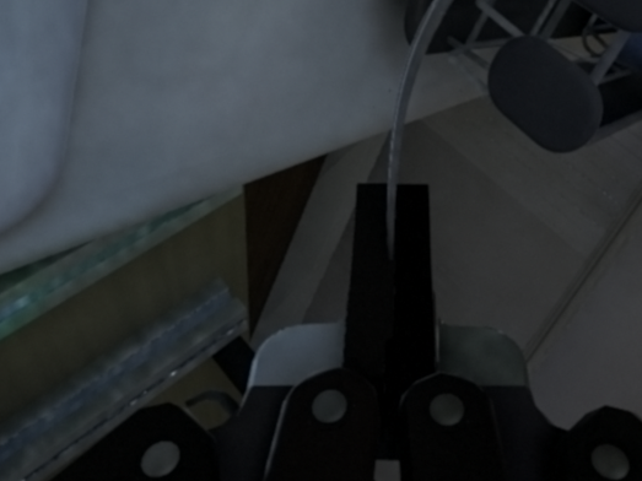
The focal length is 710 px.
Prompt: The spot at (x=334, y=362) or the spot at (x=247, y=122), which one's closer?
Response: spot at (x=334, y=362)

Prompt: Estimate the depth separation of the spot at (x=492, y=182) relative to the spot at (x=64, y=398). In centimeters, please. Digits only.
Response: 143.8

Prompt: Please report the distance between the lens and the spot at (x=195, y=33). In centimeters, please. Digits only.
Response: 29.1

